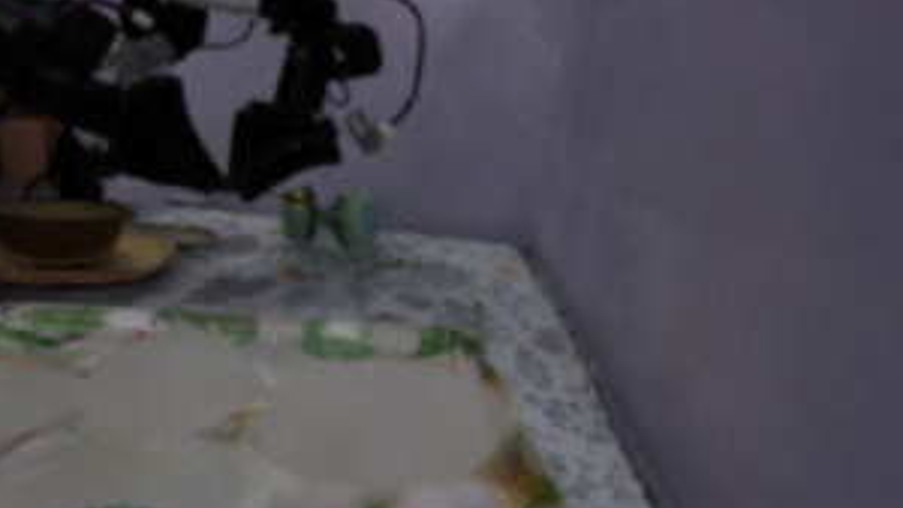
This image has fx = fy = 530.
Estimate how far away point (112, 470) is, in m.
0.30
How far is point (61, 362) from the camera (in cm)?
41.2
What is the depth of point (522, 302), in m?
0.75
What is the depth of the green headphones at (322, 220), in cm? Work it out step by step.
Physical size ≈ 17.5 cm
Opposite edges: (280, 220), (384, 220)
Size in the image = 384 - 280 = 104 px
Depth = focal length · physical size / size in the image = 530 · 17.5 / 104 = 89.2 cm
